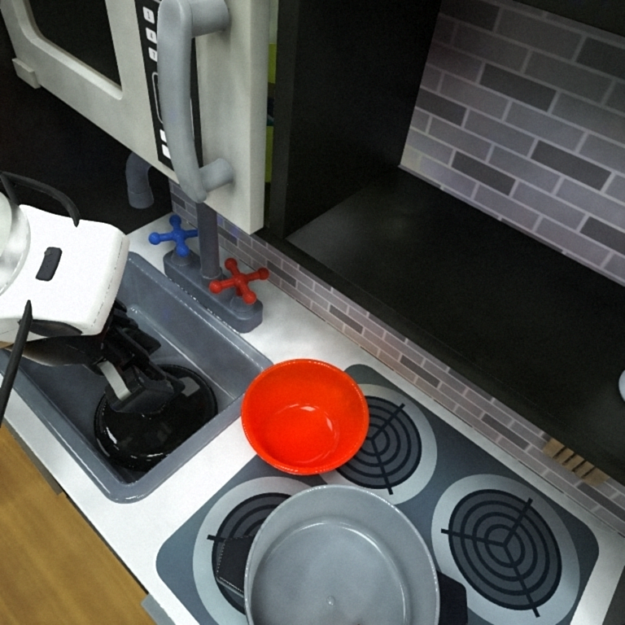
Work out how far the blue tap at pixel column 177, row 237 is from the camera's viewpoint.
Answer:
About 20 inches
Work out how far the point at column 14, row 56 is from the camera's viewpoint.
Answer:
About 16 inches
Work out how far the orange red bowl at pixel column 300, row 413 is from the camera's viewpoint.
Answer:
About 18 inches
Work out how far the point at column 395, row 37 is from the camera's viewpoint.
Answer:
About 10 inches
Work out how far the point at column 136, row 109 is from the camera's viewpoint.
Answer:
About 12 inches
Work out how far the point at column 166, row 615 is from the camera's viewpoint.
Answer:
About 15 inches
